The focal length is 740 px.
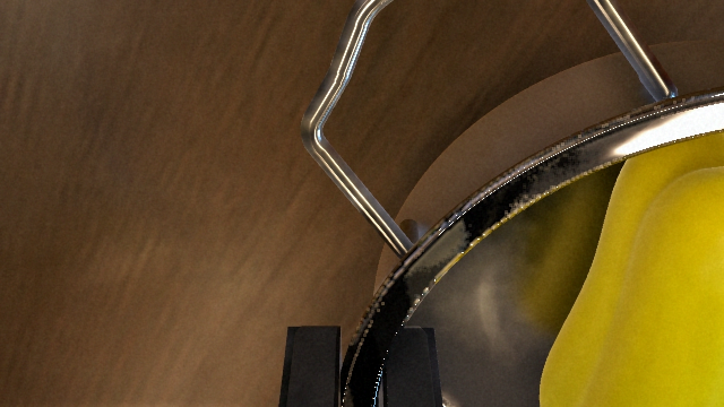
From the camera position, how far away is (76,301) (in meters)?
0.173

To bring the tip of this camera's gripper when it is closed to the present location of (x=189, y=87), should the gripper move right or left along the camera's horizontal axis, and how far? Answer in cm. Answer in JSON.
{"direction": "left", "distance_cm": 3.4}

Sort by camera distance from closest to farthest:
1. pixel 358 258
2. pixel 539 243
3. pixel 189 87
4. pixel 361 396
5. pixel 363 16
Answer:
pixel 363 16
pixel 361 396
pixel 539 243
pixel 189 87
pixel 358 258

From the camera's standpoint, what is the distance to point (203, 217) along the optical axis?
0.161 metres

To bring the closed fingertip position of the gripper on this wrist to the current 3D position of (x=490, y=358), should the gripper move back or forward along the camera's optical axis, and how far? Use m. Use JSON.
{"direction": "forward", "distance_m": 0.025}

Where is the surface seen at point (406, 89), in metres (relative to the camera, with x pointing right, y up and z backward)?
(0.009, 0.022, -0.146)

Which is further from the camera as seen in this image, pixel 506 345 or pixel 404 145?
pixel 404 145

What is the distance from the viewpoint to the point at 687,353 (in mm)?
83

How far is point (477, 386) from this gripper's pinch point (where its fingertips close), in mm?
37

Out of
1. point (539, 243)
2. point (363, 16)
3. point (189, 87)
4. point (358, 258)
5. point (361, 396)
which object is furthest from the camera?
point (358, 258)

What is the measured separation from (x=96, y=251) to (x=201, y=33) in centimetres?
5.8

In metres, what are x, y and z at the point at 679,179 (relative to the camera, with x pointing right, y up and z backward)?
(0.038, 0.003, -0.089)

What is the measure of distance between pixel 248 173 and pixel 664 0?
0.288 feet

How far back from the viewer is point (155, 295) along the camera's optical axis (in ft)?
0.567

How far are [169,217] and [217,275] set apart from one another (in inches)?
0.73

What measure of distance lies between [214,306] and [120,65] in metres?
0.062

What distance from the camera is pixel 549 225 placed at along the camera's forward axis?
11.7 centimetres

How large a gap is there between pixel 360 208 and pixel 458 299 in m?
0.044

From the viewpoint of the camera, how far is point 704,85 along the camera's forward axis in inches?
3.36

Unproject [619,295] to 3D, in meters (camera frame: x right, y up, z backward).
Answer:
(0.034, -0.012, -0.098)

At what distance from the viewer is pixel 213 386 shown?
0.623 ft

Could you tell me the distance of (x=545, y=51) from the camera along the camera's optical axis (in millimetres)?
143

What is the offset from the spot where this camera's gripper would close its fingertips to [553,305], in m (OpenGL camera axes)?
(0.032, 0.008, -0.018)

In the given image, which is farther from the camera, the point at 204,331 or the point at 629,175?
the point at 204,331

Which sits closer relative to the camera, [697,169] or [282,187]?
[697,169]

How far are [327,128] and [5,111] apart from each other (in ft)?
0.207

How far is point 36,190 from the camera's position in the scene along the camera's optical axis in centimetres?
15.6
